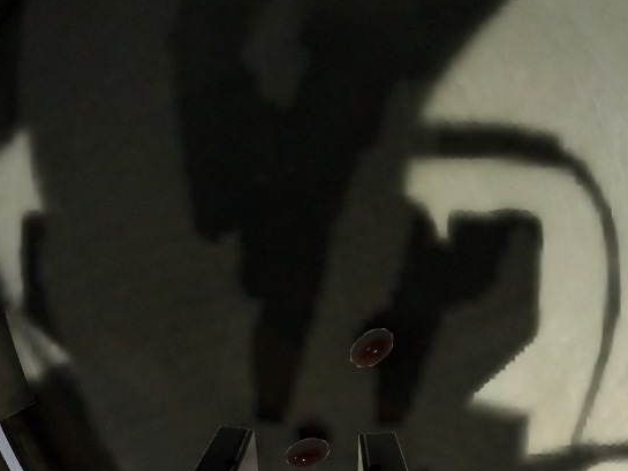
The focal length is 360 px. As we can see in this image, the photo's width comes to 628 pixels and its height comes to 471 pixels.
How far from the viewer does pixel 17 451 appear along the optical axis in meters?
0.07

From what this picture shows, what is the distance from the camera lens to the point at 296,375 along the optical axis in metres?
0.08

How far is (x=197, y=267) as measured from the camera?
0.08 meters

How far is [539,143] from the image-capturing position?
0.08 meters

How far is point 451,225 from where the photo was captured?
3.04 inches

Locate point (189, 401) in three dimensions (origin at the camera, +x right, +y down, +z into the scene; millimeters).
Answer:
(-31, 41, 80)

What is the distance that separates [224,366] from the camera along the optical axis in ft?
0.26

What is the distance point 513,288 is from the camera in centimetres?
7.6

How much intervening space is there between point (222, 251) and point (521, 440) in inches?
3.59

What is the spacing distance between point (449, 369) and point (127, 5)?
0.13m

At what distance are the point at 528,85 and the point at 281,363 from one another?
0.300ft

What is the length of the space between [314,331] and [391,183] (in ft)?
0.12

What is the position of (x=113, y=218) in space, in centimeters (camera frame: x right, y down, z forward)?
(-5.0, -0.4, 8.2)

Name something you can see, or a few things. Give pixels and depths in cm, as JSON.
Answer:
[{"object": "softgel", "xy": [295, 455], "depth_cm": 7.2}]

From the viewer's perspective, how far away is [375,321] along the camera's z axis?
0.08 meters
